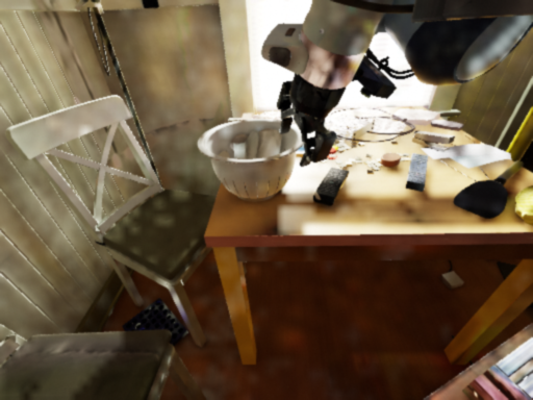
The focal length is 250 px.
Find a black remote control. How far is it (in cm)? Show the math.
Pixel: (327, 192)
Edge pixels: (321, 181), (339, 190)
Apparent size = √((339 - 321)² + (190 - 181)²) = 20 px
Actual size ≈ 5.5 cm
Distance from the camera = focal length · actual size / apparent size = 250 · 5.5 / 20 = 68.8 cm
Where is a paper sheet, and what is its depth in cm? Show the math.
Pixel: (490, 158)
Edge pixels: (457, 162), (511, 158)
Apparent size = √((511 - 457)² + (162 - 158)²) = 54 px
Actual size ≈ 17.3 cm
Distance from the camera = focal length · actual size / apparent size = 250 · 17.3 / 54 = 80.1 cm
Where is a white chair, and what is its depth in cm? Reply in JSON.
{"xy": [172, 244], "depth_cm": 88.8}
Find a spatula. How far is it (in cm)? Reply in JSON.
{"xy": [484, 202], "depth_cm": 59.3}
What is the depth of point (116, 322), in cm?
118.7
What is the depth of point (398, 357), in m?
1.009
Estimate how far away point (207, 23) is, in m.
1.105
